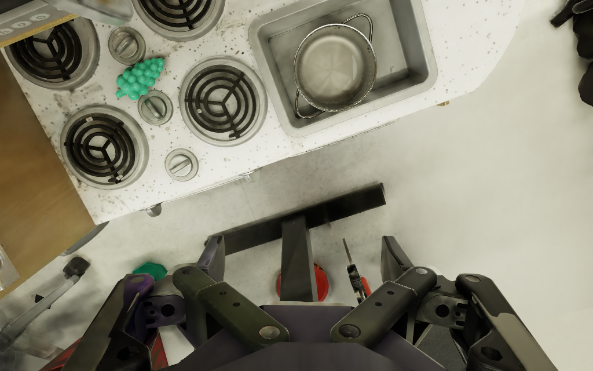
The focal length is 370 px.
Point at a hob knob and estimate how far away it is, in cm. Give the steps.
Pixel: (126, 43)
Endpoints: (120, 56), (130, 34)
Apparent size = √((130 − 120)² + (56 − 34)²) = 24 px
True size ≈ 3.6 cm
Depth = focal length × true size ÷ apparent size = 370 × 3.6 ÷ 24 = 55.5 cm
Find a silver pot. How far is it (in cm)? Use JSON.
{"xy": [312, 61], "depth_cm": 62.4}
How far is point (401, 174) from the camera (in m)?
1.203
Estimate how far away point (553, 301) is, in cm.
134.6
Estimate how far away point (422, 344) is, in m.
0.541
